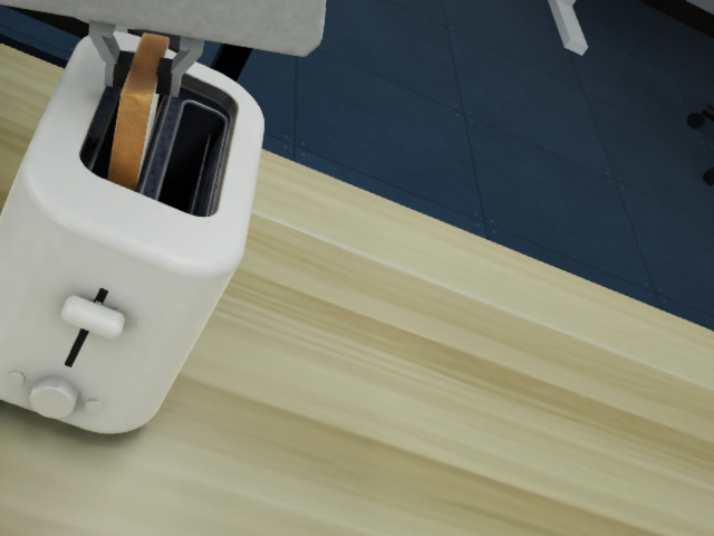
The distance between the lens and the spot at pixel 567,296 is 44.3 inches.
The nearer to the camera, of the spot at pixel 220,491 and the spot at pixel 7,176, is the spot at pixel 220,491.
The spot at pixel 311,347 has a depth from the camera of 34.8 inches.
Taking depth into account, the spot at pixel 311,347 and the spot at pixel 152,323 are 9.7 inches apart.
In this image, the depth of the spot at pixel 320,165 is roughly 98.8 inches.
